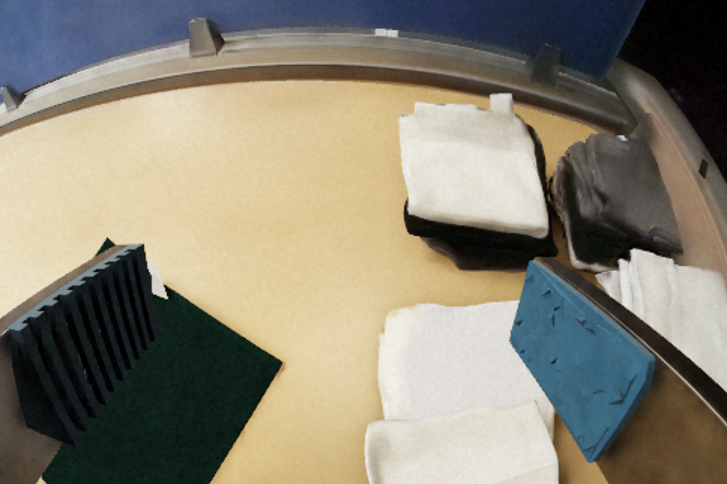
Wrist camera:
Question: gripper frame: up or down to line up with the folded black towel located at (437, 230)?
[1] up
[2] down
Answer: 2

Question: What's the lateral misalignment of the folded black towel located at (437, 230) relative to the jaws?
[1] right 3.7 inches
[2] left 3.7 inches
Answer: 1

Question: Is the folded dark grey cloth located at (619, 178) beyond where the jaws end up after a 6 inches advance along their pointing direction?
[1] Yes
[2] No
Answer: 1

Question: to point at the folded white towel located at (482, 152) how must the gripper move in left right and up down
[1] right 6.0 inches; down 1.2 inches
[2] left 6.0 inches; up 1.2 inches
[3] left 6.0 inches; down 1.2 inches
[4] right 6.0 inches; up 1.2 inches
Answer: 4

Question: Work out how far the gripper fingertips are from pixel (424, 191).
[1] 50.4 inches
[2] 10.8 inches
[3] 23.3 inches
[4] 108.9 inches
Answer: 2

